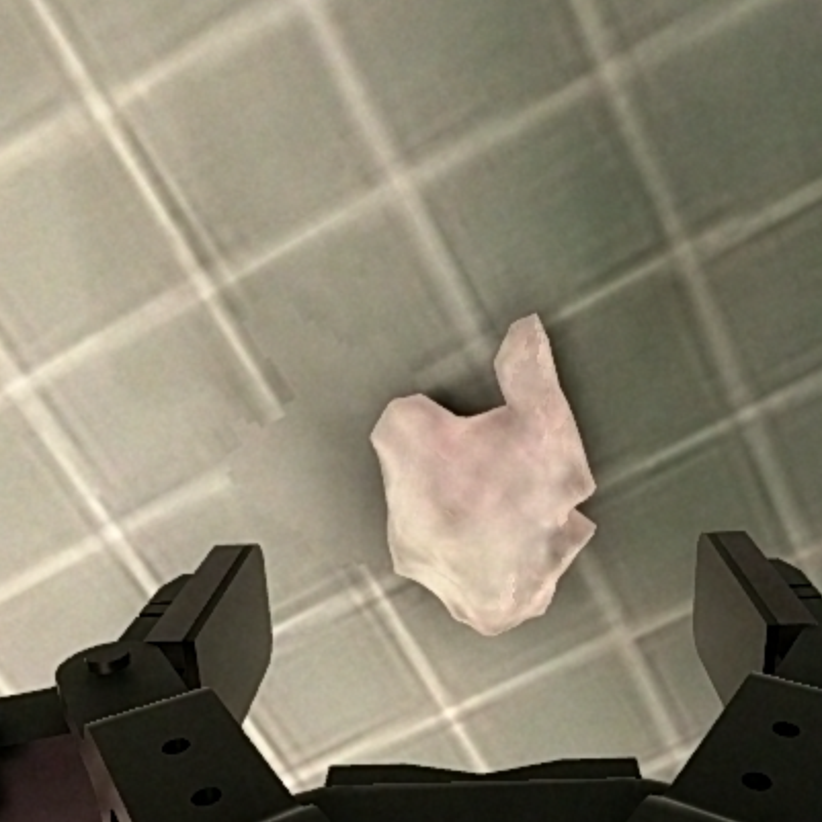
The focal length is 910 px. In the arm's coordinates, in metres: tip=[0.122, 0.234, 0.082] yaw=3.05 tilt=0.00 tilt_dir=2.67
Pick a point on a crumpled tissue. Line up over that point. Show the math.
Crumpled tissue: at (458, 529)
Spot straight below the gripper: (480, 526)
Error right in the picture: about -0.004 m
Error up in the picture: about -0.001 m
Picture right, in the arm's axes = (cos(yaw), sin(yaw)) = (cos(3.05), sin(3.05)) = (-0.996, 0.091)
Picture up, in the arm's axes = (-sin(yaw), cos(yaw)) = (-0.091, -0.996)
Move = error right * picture right + error up * picture up = -0.004 * (-0.996, 0.091) + (-0.001) * (-0.091, -0.996) = (0.004, 0.001) m
Target = tip + move = (0.122, 0.234) + (0.004, 0.001) = (0.126, 0.235) m
Distance to move = sqrt(0.004^2 + 0.001^2) = 0.004 m
Lined up to begin with (within 0.02 m)? 0.004 < 0.02, so yes
